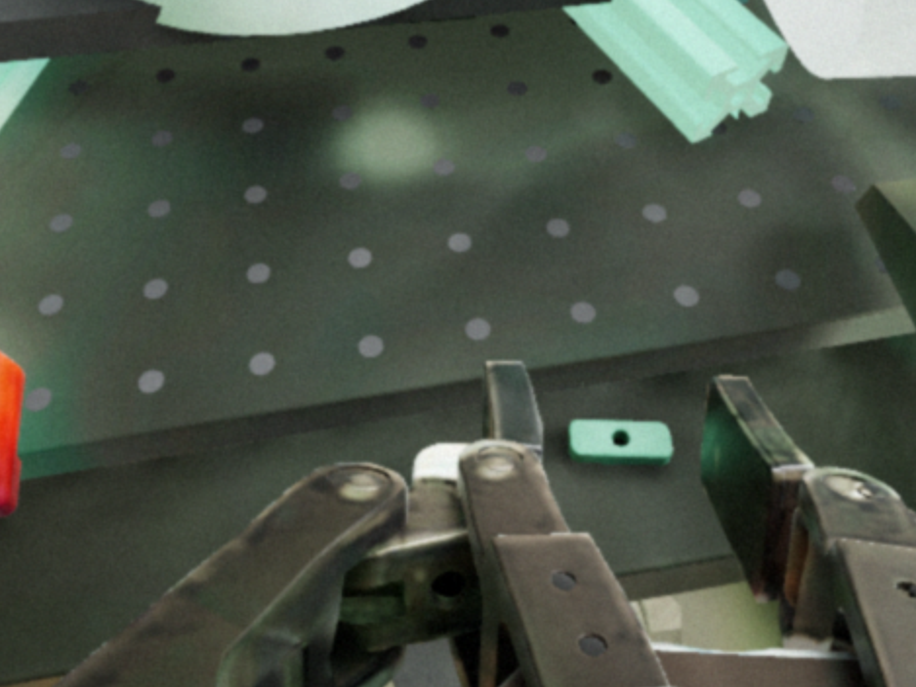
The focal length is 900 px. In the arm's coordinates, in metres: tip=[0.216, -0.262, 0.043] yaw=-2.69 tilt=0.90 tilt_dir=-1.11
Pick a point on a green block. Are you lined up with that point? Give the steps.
Green block: at (588, 442)
Where the gripper would land if it went straight down: (594, 501)
Error right in the image ~ -0.001 m
Error up in the image ~ 0.013 m
Image right, in the arm's axes = (cos(yaw), sin(yaw)) = (cos(-2.69), sin(-2.69)) = (-0.900, -0.436)
Image up, in the arm's axes = (-sin(yaw), cos(yaw)) = (0.436, -0.900)
Move = error right * image right + error up * image up = -0.001 * (-0.900, -0.436) + 0.013 * (0.436, -0.900) = (0.007, -0.011) m
New position = tip + move = (0.216, -0.262) + (0.007, -0.011) = (0.223, -0.273) m
Distance to move = sqrt(0.007**2 + (-0.011)**2) = 0.013 m
Lined up (within 0.02 m)? 0.013 < 0.02, so yes
